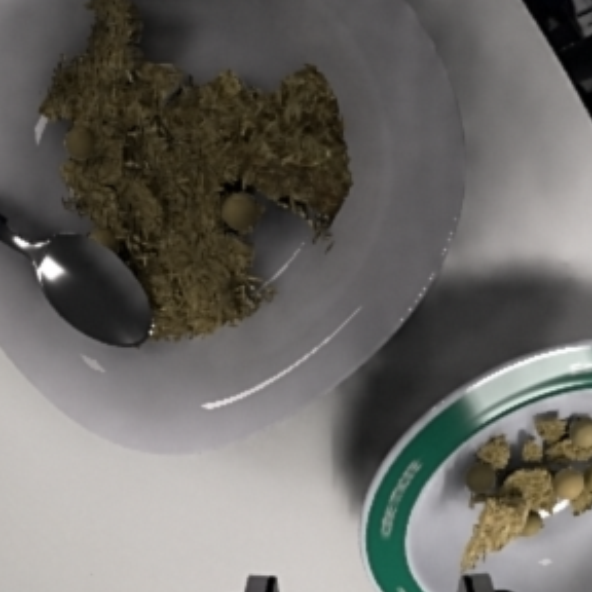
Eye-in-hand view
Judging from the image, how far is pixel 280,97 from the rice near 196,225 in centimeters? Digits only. 6.1
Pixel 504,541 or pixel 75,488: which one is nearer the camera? pixel 504,541
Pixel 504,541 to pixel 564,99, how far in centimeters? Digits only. 18.3
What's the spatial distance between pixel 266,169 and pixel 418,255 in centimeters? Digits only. 6.8
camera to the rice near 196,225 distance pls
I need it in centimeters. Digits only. 20.1
